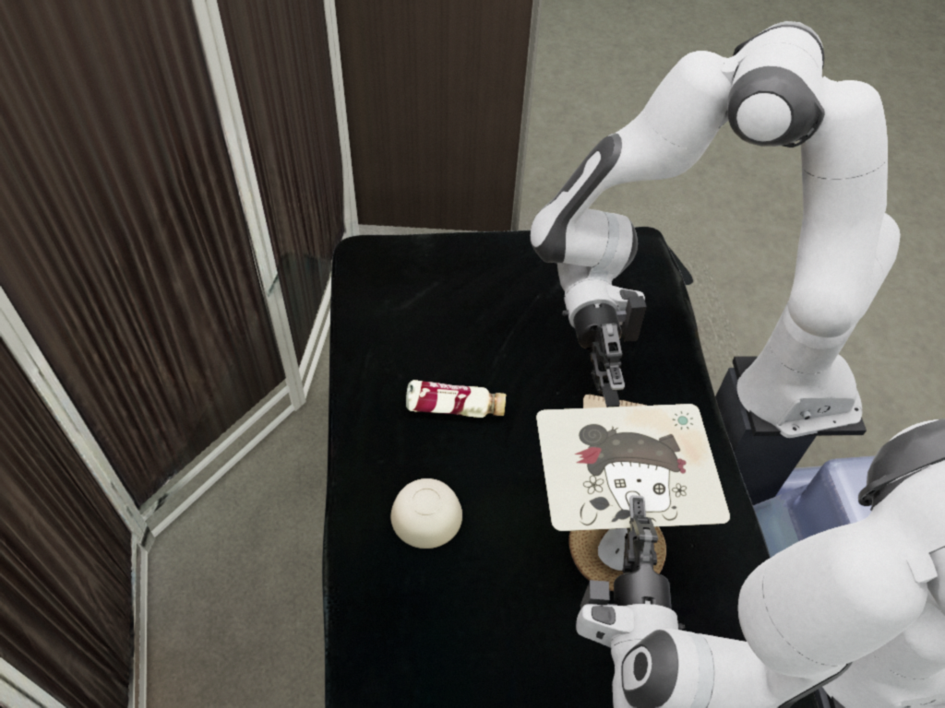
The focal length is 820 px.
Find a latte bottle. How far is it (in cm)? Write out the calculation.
Pixel: (421, 400)
Edge pixels: (406, 394), (494, 403)
Size in pixels = √((494 − 406)² + (403 − 394)²) = 88 px
Real size ≈ 15.7 cm
Depth = focal length × real size / size in pixels = 820 × 15.7 / 88 = 146.3 cm
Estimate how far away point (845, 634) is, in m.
0.693
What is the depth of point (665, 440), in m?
1.267
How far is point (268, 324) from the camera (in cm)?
203.6
